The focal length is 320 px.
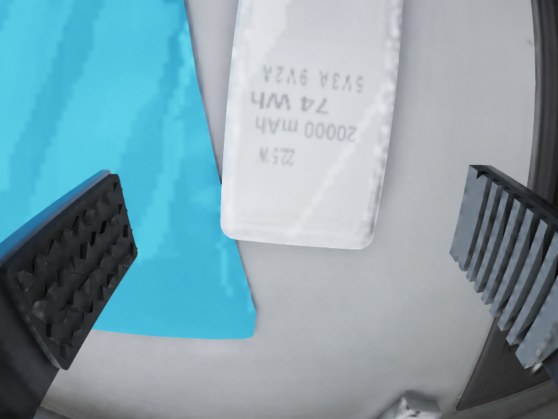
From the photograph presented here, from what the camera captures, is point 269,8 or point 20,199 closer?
point 269,8

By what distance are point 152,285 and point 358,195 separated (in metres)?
0.13

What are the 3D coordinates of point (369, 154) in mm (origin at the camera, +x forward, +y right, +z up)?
(122, 36, 22)

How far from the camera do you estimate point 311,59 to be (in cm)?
11.1

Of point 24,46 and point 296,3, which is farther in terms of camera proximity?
point 24,46

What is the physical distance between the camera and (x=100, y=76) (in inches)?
5.38

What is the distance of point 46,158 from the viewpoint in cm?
15.1

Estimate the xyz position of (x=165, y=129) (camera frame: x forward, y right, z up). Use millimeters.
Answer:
(145, -56, 38)

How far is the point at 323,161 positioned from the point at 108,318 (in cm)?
17.1

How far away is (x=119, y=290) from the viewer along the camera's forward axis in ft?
0.57

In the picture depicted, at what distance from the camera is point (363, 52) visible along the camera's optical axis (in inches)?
4.31

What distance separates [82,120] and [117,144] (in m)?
0.03

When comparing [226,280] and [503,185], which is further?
[226,280]

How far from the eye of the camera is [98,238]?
57 mm

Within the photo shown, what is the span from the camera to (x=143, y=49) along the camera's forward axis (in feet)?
0.44

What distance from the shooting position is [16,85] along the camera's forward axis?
0.14 m

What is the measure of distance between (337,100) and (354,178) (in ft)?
0.11
